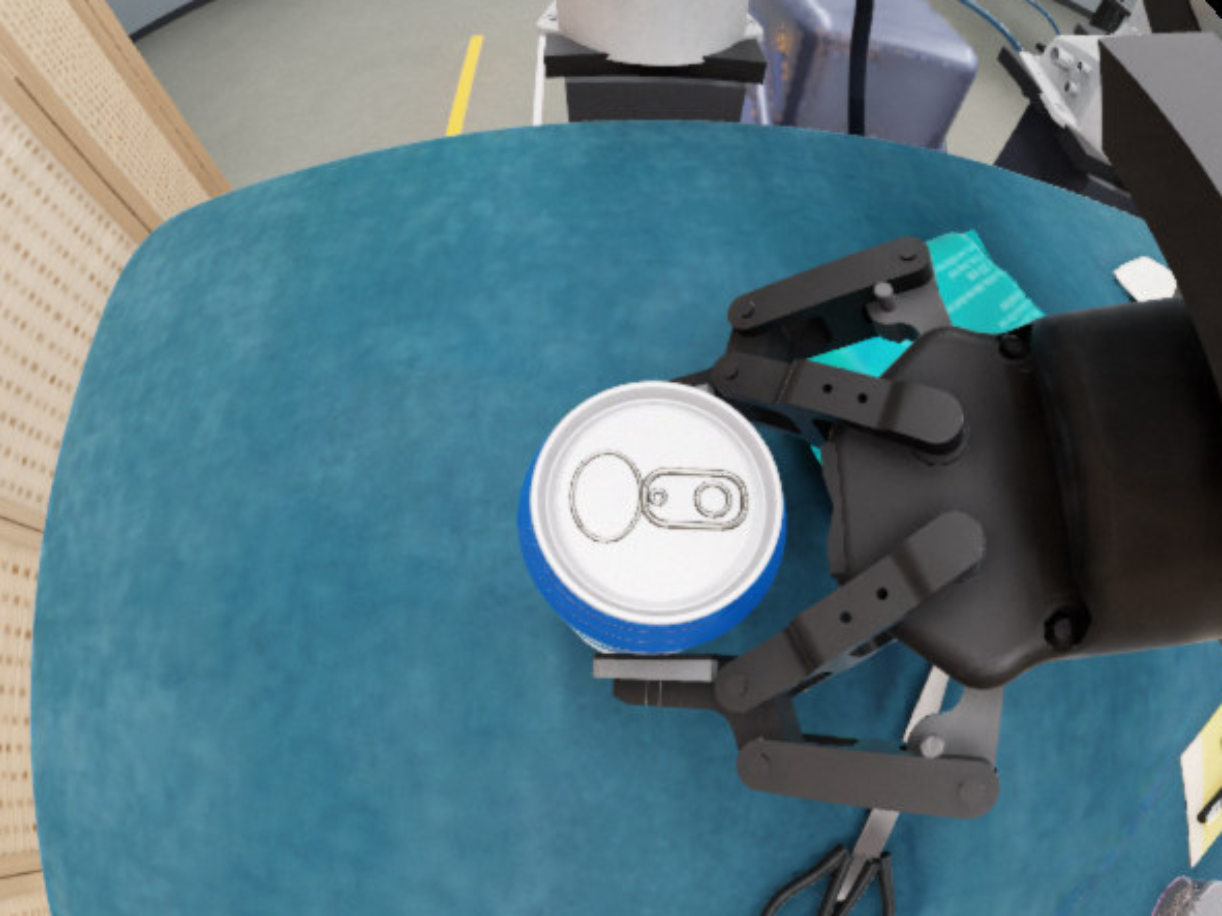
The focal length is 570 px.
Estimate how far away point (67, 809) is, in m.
0.233
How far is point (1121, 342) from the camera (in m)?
0.064
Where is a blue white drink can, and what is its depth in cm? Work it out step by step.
Location: (704, 503)
Opposite edges: (531, 578), (773, 457)
Apparent size = √((773 − 531)² + (578 − 457)²) = 271 px
Actual size ≈ 6.0 cm
Depth = focal length × actual size ÷ apparent size = 570 × 6.0 ÷ 271 = 12.6 cm
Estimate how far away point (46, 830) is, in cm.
23.0
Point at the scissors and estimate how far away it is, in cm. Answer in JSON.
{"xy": [850, 890], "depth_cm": 20.0}
